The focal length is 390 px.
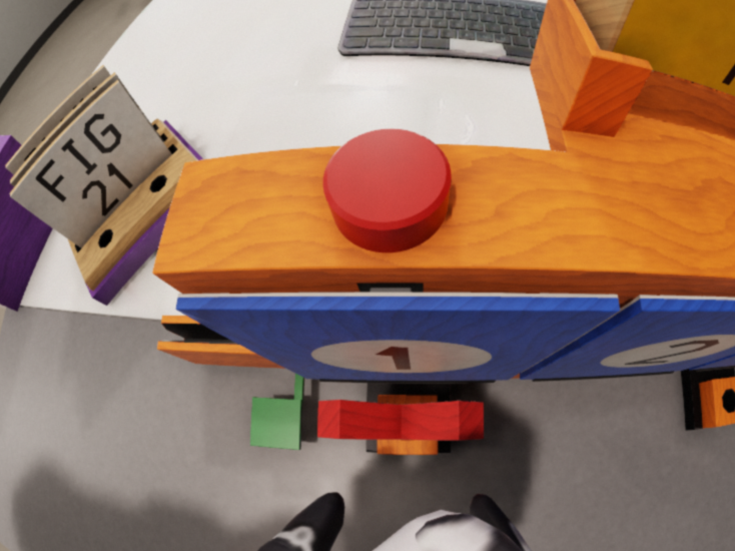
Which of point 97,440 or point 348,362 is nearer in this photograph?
point 348,362

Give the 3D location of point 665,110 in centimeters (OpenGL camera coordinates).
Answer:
(8.4, 5.1, -8.4)

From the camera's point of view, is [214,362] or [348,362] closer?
[348,362]

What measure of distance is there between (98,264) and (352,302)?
271 mm

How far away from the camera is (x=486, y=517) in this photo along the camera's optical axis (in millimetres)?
101

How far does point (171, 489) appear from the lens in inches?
8.65

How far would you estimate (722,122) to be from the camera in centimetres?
8.2

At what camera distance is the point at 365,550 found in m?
0.193

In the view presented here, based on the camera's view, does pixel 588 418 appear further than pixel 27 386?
No

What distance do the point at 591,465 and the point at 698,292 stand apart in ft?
0.568

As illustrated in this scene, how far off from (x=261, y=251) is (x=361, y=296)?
0.023 m

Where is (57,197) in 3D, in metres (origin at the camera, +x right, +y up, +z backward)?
(-0.230, 0.061, -0.225)

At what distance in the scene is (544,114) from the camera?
9.6 cm

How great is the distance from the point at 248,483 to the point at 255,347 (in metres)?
0.148

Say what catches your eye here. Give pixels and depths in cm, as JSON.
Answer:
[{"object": "tile", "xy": [107, 152], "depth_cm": 24.0}, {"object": "cross", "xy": [429, 420], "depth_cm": 11.7}, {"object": "keyboard", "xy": [470, 37], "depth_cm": 33.7}, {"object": "bar", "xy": [647, 15], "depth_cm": 5.3}]

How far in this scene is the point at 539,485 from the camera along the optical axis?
0.637 feet

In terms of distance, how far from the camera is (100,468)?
9.06 inches

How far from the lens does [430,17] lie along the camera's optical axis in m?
0.354
